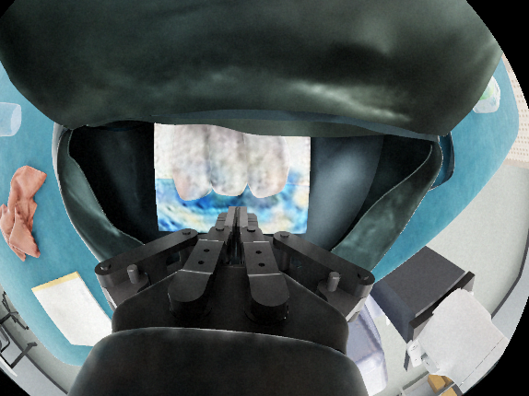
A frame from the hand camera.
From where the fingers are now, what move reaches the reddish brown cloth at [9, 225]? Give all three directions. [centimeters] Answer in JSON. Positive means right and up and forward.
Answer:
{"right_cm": -39.5, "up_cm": -3.7, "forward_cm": 2.2}
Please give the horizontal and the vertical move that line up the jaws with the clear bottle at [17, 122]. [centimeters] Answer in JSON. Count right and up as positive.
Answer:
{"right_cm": -33.8, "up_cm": 12.3}
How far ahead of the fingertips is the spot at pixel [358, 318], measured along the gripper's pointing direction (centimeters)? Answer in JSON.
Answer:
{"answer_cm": 9.5}
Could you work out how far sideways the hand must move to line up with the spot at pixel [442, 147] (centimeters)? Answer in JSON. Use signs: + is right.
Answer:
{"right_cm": 25.6}
